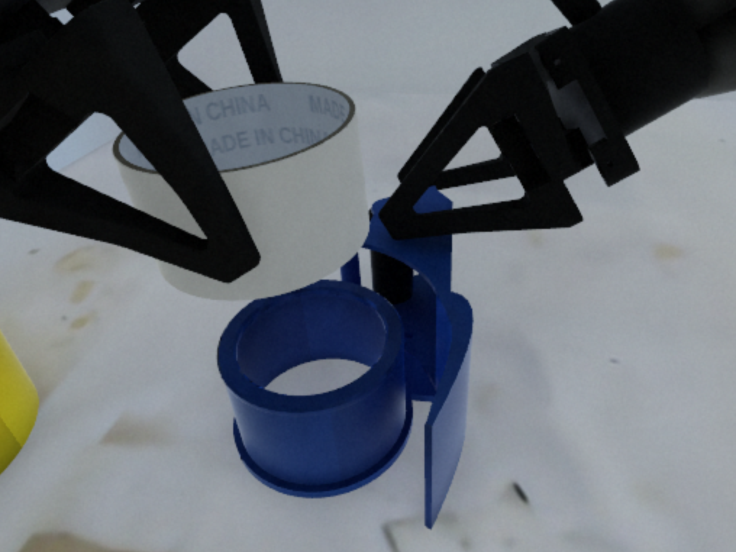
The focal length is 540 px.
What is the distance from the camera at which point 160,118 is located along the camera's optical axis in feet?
0.40

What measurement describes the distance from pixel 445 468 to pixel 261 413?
6.7 centimetres

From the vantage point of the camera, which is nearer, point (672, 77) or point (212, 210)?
point (212, 210)

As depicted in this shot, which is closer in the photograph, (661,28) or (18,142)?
(18,142)

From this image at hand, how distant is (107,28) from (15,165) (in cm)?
4.7

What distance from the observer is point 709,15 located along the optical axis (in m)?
0.21

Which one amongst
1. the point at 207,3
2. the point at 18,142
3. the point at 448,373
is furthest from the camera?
the point at 207,3

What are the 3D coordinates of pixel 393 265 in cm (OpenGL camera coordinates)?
(1.3, 0.5, -27.1)

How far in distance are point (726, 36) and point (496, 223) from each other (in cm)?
12.1

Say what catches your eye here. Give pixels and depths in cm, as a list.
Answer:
- blue tape dispenser (390,331): 20.8 cm

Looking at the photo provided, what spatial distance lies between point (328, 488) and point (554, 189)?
141mm

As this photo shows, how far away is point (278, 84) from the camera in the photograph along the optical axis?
208mm

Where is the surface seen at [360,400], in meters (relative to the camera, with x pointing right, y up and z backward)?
(-0.003, -0.043, -0.185)

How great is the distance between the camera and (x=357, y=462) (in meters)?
0.20

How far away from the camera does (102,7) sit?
0.355 feet

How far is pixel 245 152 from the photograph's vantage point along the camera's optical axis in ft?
0.74

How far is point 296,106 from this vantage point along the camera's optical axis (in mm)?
212

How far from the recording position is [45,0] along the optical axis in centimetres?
17.7
